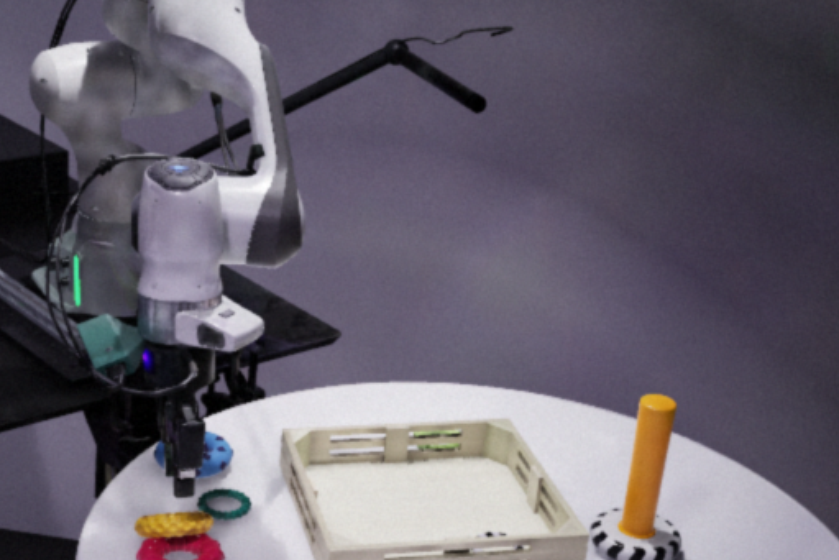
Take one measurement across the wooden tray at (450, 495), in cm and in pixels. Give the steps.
True size ~ 31.0 cm
Edge pixels: (297, 511), (559, 492)
Size in the image = sqrt((559 - 297)**2 + (511 - 492)**2) = 263 px
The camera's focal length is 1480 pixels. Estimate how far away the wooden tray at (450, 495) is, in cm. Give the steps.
Depth = focal length * true size / size in the image = 1480 * 31.0 / 263 = 174.4 cm
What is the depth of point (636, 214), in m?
3.065
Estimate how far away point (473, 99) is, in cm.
221.5
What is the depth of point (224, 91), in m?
1.652
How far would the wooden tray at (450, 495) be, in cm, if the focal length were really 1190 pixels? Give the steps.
Depth = focal length * true size / size in the image = 1190 * 31.0 / 263 = 140.3 cm
